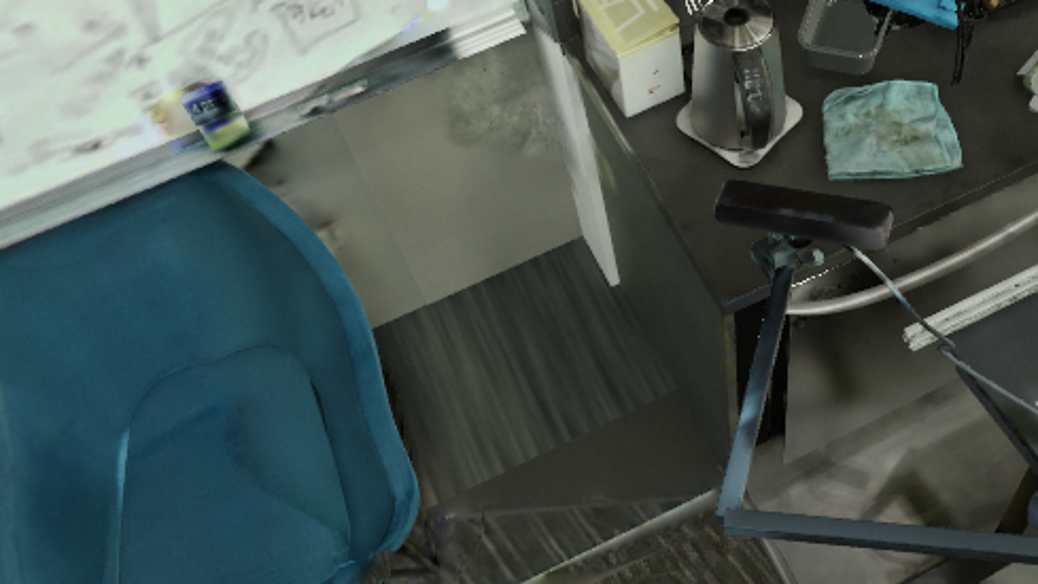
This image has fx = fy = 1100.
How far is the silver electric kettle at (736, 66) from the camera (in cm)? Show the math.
Real span ≈ 13.4 cm
Edges: (694, 65), (782, 69)
Span in pixels = √((782 - 694)² + (69 - 65)²) = 88 px
Distance from the camera = focal length · real span / span in pixels = 1100 · 13.4 / 88 = 167.5 cm
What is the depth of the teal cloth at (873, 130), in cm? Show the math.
Real span ≈ 20.5 cm
Edges: (823, 134), (952, 126)
Span in pixels = √((952 - 823)² + (134 - 126)²) = 129 px
Distance from the camera = focal length · real span / span in pixels = 1100 · 20.5 / 129 = 174.8 cm
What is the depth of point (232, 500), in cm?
206.3
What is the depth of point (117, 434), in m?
2.172
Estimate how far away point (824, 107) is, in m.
1.782
